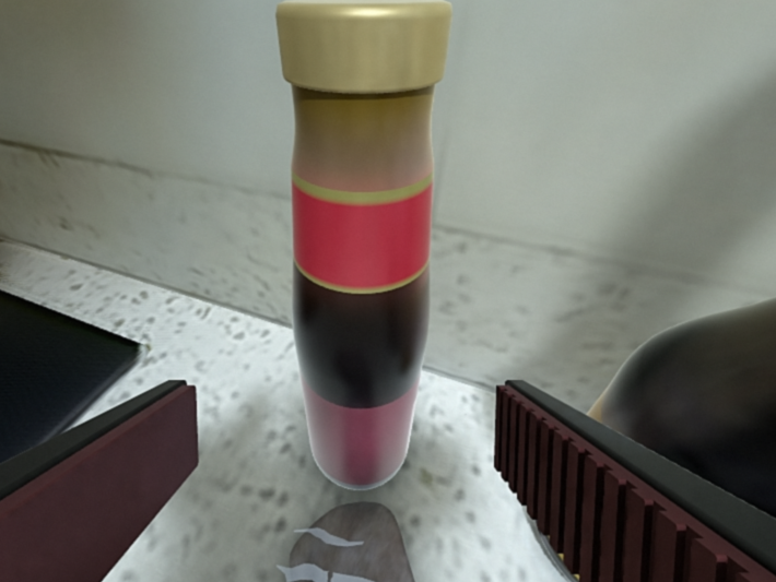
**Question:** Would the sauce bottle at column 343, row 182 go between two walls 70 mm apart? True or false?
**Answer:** True

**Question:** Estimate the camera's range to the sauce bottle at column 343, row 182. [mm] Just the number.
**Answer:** 70

